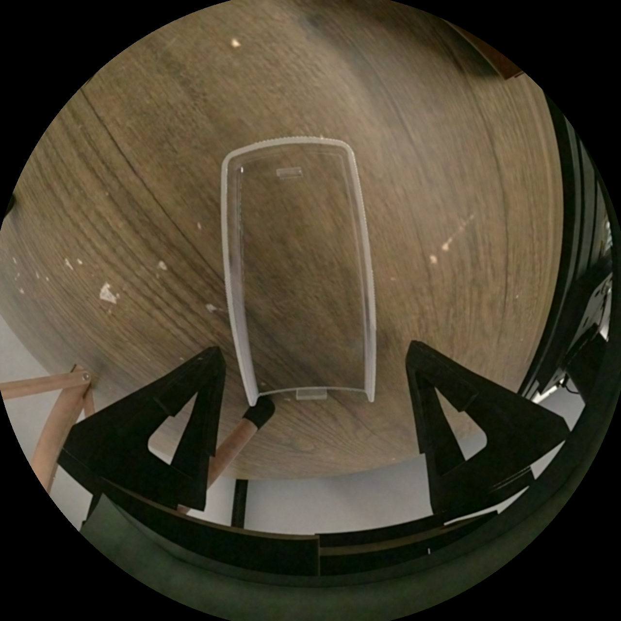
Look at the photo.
Prompt: How far does the pink tripod music stand at (x=73, y=388) lie from the point of view of this shot?
Response: 93 millimetres

Prompt: Q: distance between the pink tripod music stand at (x=73, y=388) and the clear metronome cover at (x=300, y=247)?
Response: 202 millimetres

Prompt: Guess how far the clear metronome cover at (x=300, y=247) is from the lens.
Response: 83 millimetres

Prompt: Who's farther from the camera here, the point at (x=100, y=254) or the point at (x=257, y=464)?
Response: the point at (x=257, y=464)

Prompt: Judge whether the point at (x=323, y=459) lies more than 550 millimetres away from the camera.
Response: no

Prompt: Looking at this photo, is the point at (x=67, y=263) or the point at (x=86, y=308) farther from where the picture was taken?
Response: the point at (x=86, y=308)

Prompt: Order the point at (x=531, y=389) and the point at (x=527, y=229) by distance to the camera: which is closest?
Response: the point at (x=527, y=229)

Prompt: Determine the distance from the point at (x=100, y=254) to the point at (x=257, y=464).
Response: 385 millimetres

